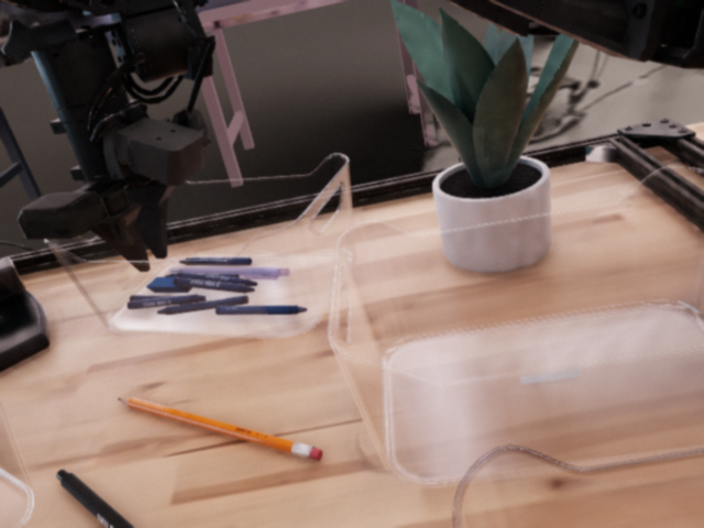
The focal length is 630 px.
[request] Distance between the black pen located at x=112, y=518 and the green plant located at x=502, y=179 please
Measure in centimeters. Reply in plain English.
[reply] Somewhere around 38.8 cm.
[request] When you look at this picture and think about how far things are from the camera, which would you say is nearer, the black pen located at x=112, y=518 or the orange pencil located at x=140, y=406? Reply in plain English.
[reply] That would be the black pen.
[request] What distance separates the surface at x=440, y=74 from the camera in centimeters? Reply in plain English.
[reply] The camera is 55.5 cm from the surface at x=440, y=74.
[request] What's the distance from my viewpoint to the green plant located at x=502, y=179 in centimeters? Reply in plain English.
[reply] Around 54.1 cm.
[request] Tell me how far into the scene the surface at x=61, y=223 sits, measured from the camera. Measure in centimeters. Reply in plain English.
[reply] Roughly 46.6 cm from the viewpoint.
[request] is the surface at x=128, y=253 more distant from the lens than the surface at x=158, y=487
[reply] Yes
